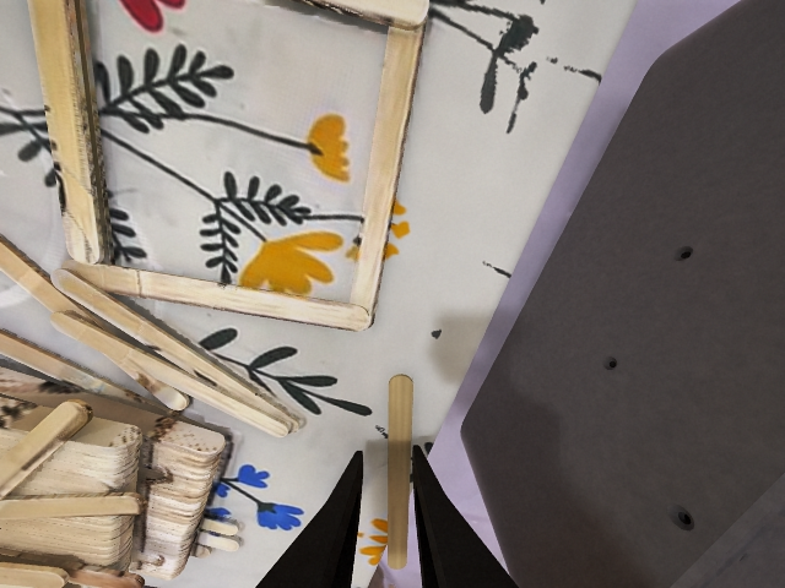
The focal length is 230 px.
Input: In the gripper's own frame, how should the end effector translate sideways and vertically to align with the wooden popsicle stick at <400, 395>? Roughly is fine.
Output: 1 centimeter to the right, 3 centimeters up
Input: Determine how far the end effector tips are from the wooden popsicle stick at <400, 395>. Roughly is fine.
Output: ~3 centimeters
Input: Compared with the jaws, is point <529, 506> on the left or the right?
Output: Right
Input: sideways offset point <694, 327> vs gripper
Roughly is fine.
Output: 17 centimeters to the right
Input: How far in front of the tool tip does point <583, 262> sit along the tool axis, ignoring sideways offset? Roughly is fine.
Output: ~12 centimeters
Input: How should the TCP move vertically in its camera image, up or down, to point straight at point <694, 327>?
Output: Up
